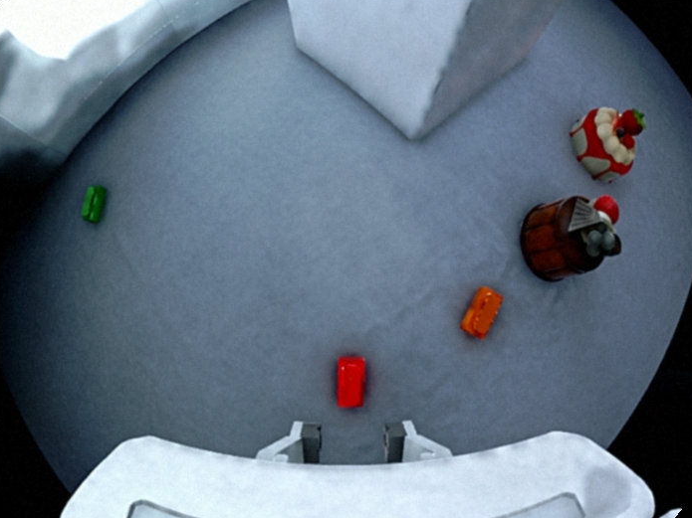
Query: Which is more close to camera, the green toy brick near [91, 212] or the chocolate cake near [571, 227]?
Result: The chocolate cake
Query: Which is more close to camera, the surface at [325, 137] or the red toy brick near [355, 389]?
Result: The red toy brick near [355, 389]
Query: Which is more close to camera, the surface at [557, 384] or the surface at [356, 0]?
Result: The surface at [356, 0]
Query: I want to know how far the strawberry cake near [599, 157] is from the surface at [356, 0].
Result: 22.4 centimeters
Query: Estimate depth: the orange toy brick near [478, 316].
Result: 17.0 centimeters
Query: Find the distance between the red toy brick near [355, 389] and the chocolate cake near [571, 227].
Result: 16.4 centimeters
